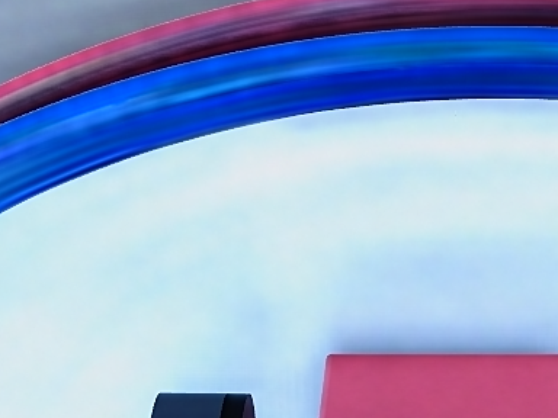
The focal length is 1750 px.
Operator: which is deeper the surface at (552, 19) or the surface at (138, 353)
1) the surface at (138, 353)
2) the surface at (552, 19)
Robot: 1) the surface at (138, 353)
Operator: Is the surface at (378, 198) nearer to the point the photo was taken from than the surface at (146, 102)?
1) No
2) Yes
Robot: 1) No
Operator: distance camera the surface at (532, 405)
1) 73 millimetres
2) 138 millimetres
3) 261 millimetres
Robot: 2) 138 millimetres
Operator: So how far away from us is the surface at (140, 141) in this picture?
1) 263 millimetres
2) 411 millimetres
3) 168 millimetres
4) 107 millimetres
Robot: 4) 107 millimetres
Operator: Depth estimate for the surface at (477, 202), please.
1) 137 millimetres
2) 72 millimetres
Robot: 1) 137 millimetres
